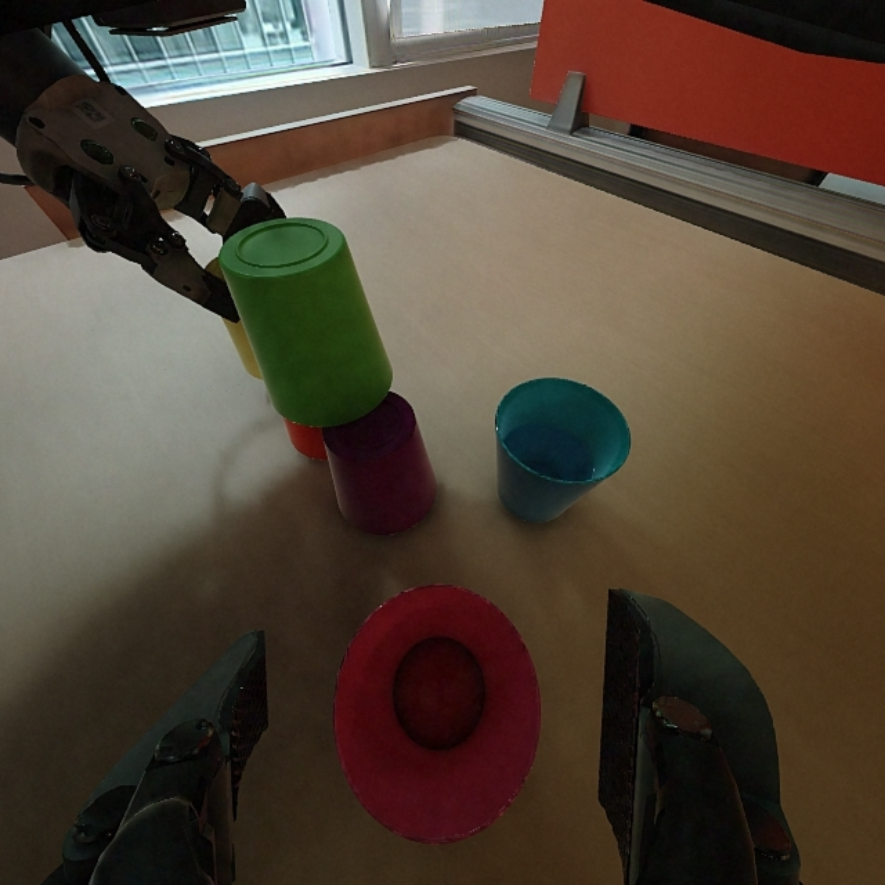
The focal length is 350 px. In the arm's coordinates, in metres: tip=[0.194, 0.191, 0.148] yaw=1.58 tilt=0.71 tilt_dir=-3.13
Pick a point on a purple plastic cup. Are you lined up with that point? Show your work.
Purple plastic cup: at (360, 461)
Where the gripper would land if it went straight down: (439, 652)
Error right in the picture ≈ -0.041 m
Error up in the picture ≈ 0.081 m
Picture right, in the arm's axes = (cos(yaw), sin(yaw)) = (cos(1.58), sin(1.58)) = (-0.009, 1.000)
Picture up, in the arm's axes = (-sin(yaw), cos(yaw)) = (-1.000, -0.009)
Move = error right × picture right + error up × picture up = -0.041 × (-0.009, 1.000) + 0.081 × (-1.000, -0.009) = (-0.081, -0.042) m
Goal = tip + move = (0.194, 0.191) + (-0.081, -0.042) = (0.113, 0.149) m
Distance to move = √((-0.081)² + (-0.042)²) = 0.091 m
Lined up (within 0.02 m)? 0.091 ≥ 0.02, so no
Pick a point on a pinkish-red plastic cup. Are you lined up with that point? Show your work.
Pinkish-red plastic cup: at (404, 704)
Where the gripper would land if it went straight down: (439, 652)
Error right in the picture ≈ -0.019 m
Error up in the picture ≈ -0.024 m
Picture right, in the arm's axes = (cos(yaw), sin(yaw)) = (cos(1.58), sin(1.58)) = (-0.009, 1.000)
Picture up, in the arm's axes = (-sin(yaw), cos(yaw)) = (-1.000, -0.009)
Move = error right × picture right + error up × picture up = -0.019 × (-0.009, 1.000) + (-0.024) × (-1.000, -0.009) = (0.024, -0.019) m
Goal = tip + move = (0.194, 0.191) + (0.024, -0.019) = (0.218, 0.172) m
Distance to move = √(0.024² + (-0.019)²) = 0.031 m
Lined up (within 0.02 m)? 0.031 ≥ 0.02, so no
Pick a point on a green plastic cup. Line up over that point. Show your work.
Green plastic cup: at (327, 369)
Where the gripper would land if it went straight down: (439, 652)
Error right in the picture ≈ -0.054 m
Error up in the picture ≈ 0.111 m
Picture right, in the arm's axes = (cos(yaw), sin(yaw)) = (cos(1.58), sin(1.58)) = (-0.009, 1.000)
Picture up, in the arm's axes = (-sin(yaw), cos(yaw)) = (-1.000, -0.009)
Move = error right × picture right + error up × picture up = -0.054 × (-0.009, 1.000) + 0.111 × (-1.000, -0.009) = (-0.111, -0.055) m
Goal = tip + move = (0.194, 0.191) + (-0.111, -0.055) = (0.083, 0.136) m
Distance to move = √((-0.111)² + (-0.055)²) = 0.124 m
Already lined up (within 0.02 m)? 0.124 ≥ 0.02, so no
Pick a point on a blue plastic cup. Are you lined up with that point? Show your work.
Blue plastic cup: at (548, 423)
Where the gripper would land if it went straight down: (439, 652)
Error right in the picture ≈ 0.076 m
Error up in the picture ≈ 0.135 m
Picture right, in the arm's axes = (cos(yaw), sin(yaw)) = (cos(1.58), sin(1.58)) = (-0.009, 1.000)
Picture up, in the arm's axes = (-sin(yaw), cos(yaw)) = (-1.000, -0.009)
Move = error right × picture right + error up × picture up = 0.076 × (-0.009, 1.000) + 0.135 × (-1.000, -0.009) = (-0.136, 0.075) m
Goal = tip + move = (0.194, 0.191) + (-0.136, 0.075) = (0.058, 0.266) m
Distance to move = √((-0.136)² + 0.075²) = 0.155 m
Lined up (within 0.02 m)? 0.155 ≥ 0.02, so no
